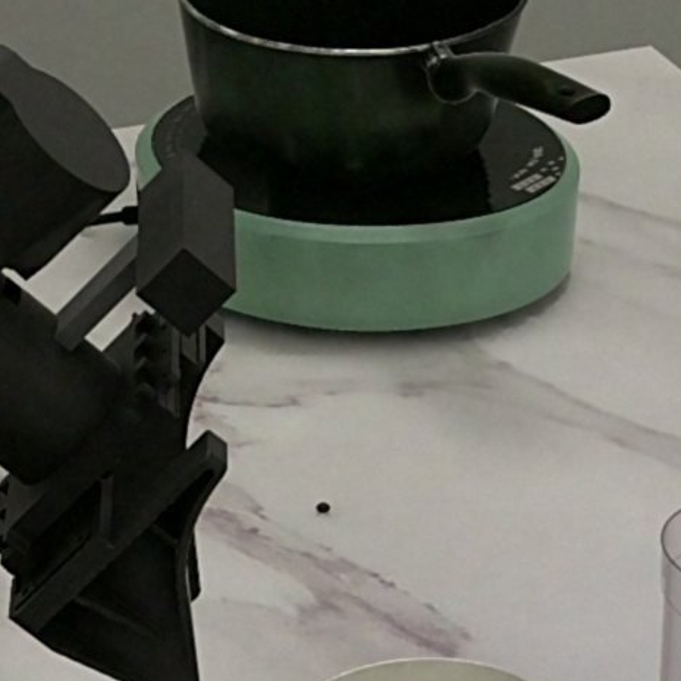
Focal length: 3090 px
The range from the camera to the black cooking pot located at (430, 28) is 6.0 ft.
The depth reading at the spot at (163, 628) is 3.8 ft.
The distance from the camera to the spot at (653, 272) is 6.0 ft.
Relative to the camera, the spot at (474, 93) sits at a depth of 5.5 ft.
